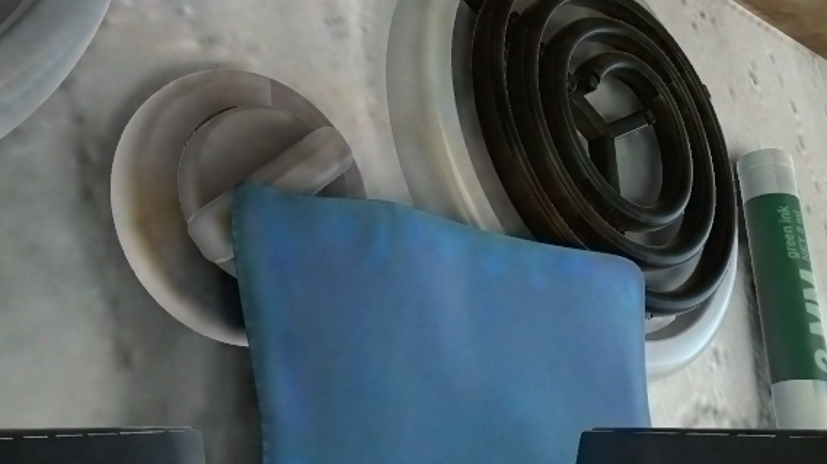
Lining the jaws up with the spot at <79, 138> requires a translation of 52 mm to the left and 26 mm up.
The green marker at <789, 261> is positioned to the gripper's right.
The along-axis distance from the fingertips to the green marker at <789, 261> works out to 134 mm.
Measured sideways from the fingers, the position of the spot at <339, 189> is 7 mm to the left.
